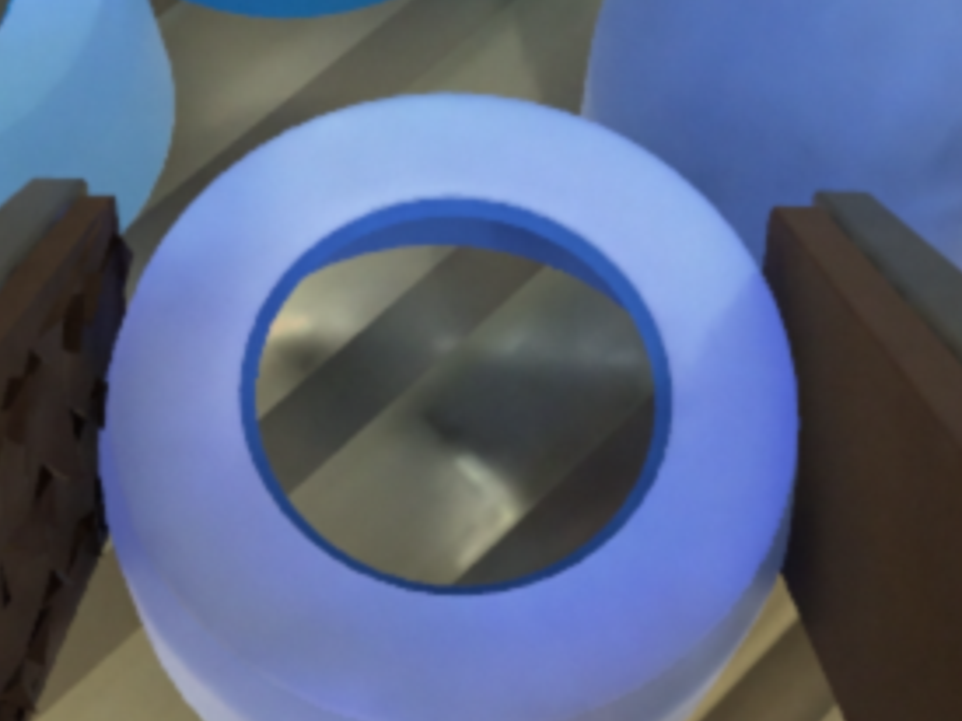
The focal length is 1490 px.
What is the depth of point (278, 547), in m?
0.080
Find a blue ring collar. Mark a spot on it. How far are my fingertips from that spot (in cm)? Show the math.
Where the fingertips would meet: pixel (448, 342), depth ≈ 9.7 cm
Blue ring collar: pixel (341, 652), depth ≈ 7.8 cm
Forward = object depth − fingertip depth = 7.8 − 9.7 = -1.9 cm
Right of the fingertips ≈ -0.6 cm
Down from the fingertips ≈ 1.7 cm
Distance = √(forward² + right² + down²) = √((-1.9)² + (-0.6)² + 1.7²) = 2.6 cm
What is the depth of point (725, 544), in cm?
8.1
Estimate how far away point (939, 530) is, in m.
0.061
